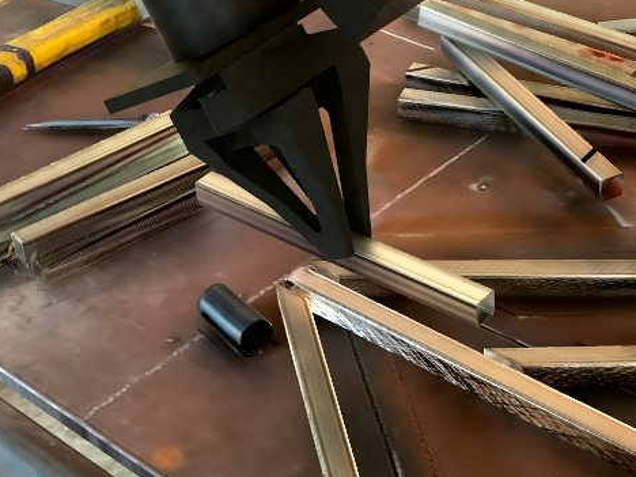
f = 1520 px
Q1. Which is at less depth: the rectangular bar at <423, 106> or the short shiny dark cylinder at <226, 307>?
A1. short shiny dark cylinder

Q2. Which is at less depth: pixel <15, 449> or the marked bar at <491, 71>?
A2. pixel <15, 449>

Q3. Which is at less depth: pixel <326, 41> or the long thin bar at <165, 132>?
A3. pixel <326, 41>

Q4. Which is at less depth: pixel <93, 167> or pixel <465, 358>?
A4. pixel <465, 358>

Q5. how far is pixel <326, 41> from pixel <205, 90> in real life
Measure in millimeters.
A5. 55

Q6. Please tell me the depth of pixel <205, 90> as seen from the camera. Measure in millimeters.
A6. 570

Q7. What's the depth of pixel <228, 124> in this frame (millimeters)?
A7. 565

Q8. How far off is pixel <460, 290> from whoever took this picture (millimeters)?
A8. 590

